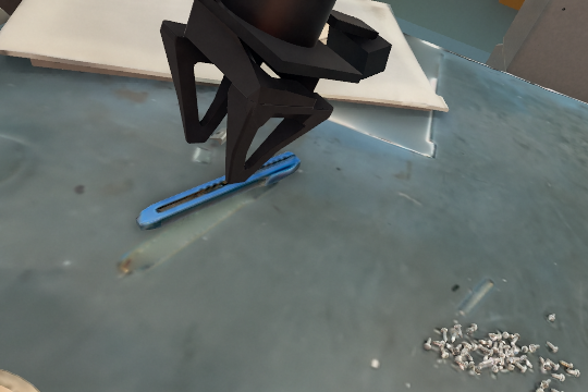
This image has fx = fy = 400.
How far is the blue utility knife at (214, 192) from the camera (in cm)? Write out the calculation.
Actual span ≈ 12.6 cm
Endpoints: (136, 223), (299, 159)
Span in the image = √((299 − 136)² + (223 − 159)²) = 175 px
Distance from the camera = focal length × actual span / span in the image = 400 × 12.6 / 175 = 28.8 cm
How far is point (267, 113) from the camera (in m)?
0.210
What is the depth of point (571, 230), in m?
0.379
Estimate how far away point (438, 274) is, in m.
0.301
